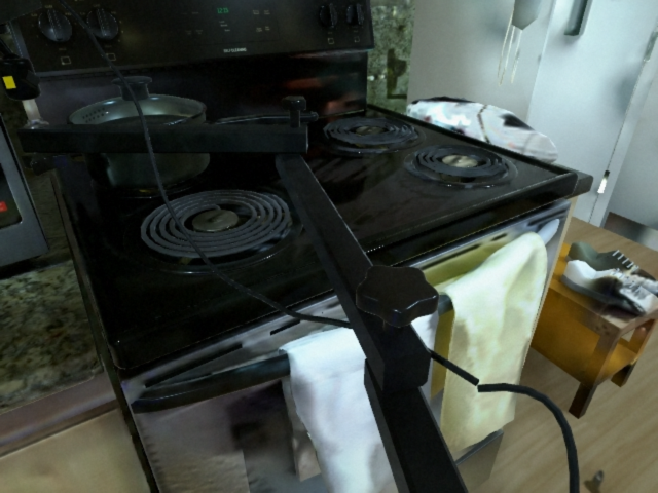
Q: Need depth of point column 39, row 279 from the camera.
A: 23 in
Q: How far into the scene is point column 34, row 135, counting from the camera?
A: 15 in
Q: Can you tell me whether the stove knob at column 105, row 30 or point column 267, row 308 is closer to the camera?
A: point column 267, row 308
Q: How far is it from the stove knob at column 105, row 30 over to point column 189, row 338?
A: 24 in
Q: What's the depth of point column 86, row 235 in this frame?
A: 23 in
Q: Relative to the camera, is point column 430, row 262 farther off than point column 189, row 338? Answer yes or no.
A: yes
